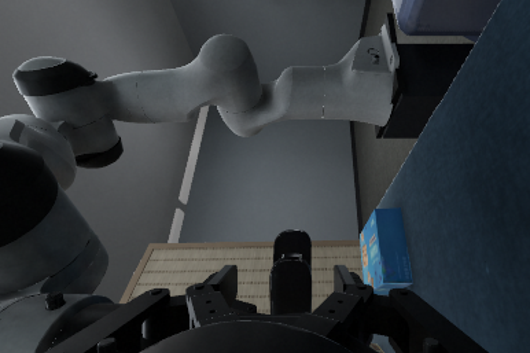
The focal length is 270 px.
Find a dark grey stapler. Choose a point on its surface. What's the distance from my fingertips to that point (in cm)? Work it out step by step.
Where the fingertips would meet: pixel (285, 280), depth: about 17.6 cm
Dark grey stapler: pixel (298, 276), depth: about 16.6 cm
Forward = object depth - fingertip depth = 16.6 - 17.6 = -1.0 cm
Right of the fingertips: about 0.9 cm
Down from the fingertips: about -0.5 cm
Total distance = sqrt(forward^2 + right^2 + down^2) = sqrt((-1.0)^2 + 0.9^2 + (-0.5)^2) = 1.4 cm
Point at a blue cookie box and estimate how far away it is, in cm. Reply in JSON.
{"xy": [374, 239], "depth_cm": 51.0}
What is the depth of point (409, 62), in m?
0.540
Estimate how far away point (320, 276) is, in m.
1.185
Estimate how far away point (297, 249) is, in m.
0.199
